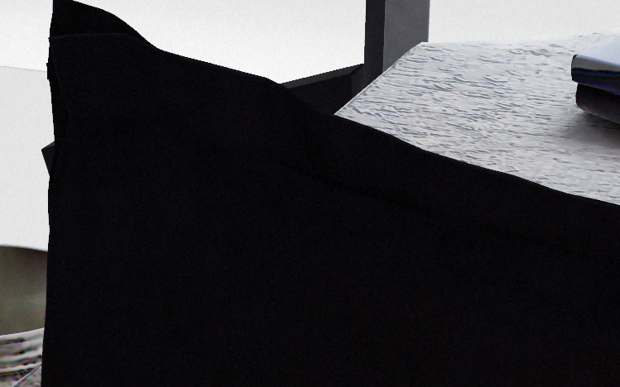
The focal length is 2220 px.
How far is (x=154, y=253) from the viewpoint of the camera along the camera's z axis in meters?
0.907

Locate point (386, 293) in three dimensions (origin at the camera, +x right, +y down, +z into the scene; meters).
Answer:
(0.029, 0.038, 0.836)

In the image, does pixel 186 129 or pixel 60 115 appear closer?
pixel 186 129

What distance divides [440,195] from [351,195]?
4.3 centimetres

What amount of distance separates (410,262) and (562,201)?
0.235 ft

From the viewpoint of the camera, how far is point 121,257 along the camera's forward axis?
91.6cm

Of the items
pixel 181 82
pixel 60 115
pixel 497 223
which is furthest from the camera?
pixel 60 115

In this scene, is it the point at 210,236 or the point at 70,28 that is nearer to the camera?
the point at 210,236

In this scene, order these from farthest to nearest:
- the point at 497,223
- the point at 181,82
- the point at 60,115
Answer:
the point at 60,115 → the point at 181,82 → the point at 497,223

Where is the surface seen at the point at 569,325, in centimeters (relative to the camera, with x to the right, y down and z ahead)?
(9.2, 4.7, 78.9)

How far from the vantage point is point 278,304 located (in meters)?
0.869

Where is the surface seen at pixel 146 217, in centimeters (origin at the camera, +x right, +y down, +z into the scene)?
(-6.6, 1.0, 90.4)

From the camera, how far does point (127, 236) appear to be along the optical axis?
911 mm

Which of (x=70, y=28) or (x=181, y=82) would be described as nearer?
(x=181, y=82)

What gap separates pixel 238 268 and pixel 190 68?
8.1 centimetres

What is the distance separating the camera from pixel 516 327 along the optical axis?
803mm

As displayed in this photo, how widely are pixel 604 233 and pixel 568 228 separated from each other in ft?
0.049

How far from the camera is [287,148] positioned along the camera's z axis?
854mm

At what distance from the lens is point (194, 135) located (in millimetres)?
877

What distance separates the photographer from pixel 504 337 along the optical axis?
2.652ft

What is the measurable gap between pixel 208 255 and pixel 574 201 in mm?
174

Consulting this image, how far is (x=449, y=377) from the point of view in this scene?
830 mm

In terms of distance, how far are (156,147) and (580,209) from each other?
0.195m
